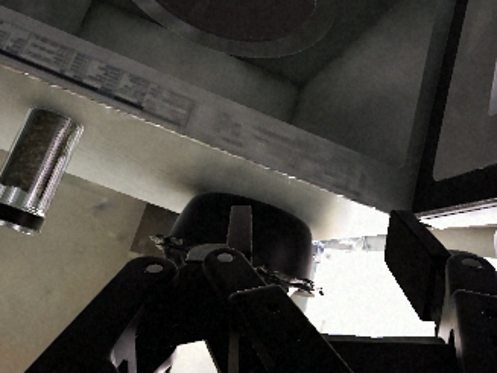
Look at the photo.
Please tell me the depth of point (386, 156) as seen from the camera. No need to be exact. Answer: 37 centimeters
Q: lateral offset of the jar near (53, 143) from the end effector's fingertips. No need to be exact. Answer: 17 centimeters to the left
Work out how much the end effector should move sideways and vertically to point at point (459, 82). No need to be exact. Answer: 13 centimeters to the right and 3 centimeters up
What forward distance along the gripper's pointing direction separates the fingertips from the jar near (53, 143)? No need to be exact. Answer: 16 centimeters
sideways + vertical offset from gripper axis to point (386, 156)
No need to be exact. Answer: 9 centimeters to the right and 3 centimeters down
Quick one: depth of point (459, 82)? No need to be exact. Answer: 33 centimeters
